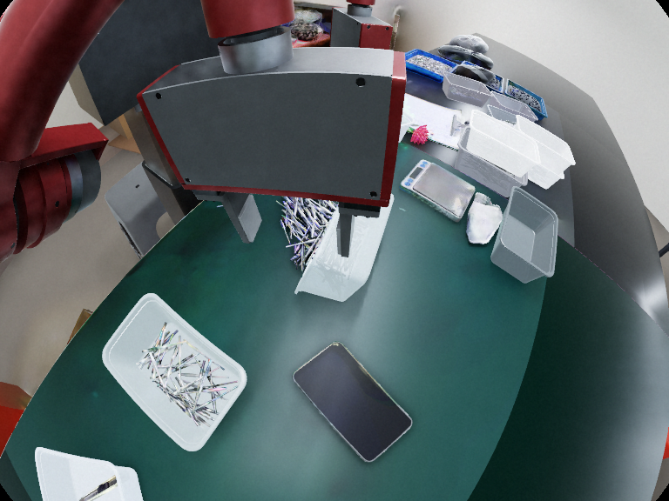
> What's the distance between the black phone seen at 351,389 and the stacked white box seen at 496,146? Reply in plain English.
My estimate is 50.0 cm.
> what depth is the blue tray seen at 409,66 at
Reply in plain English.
Around 85.6 cm.
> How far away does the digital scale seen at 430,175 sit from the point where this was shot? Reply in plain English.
50.7 cm, roughly.
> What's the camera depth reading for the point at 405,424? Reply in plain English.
Maybe 28.6 cm.
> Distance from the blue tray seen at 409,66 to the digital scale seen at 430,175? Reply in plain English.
They're about 64.4 cm apart.
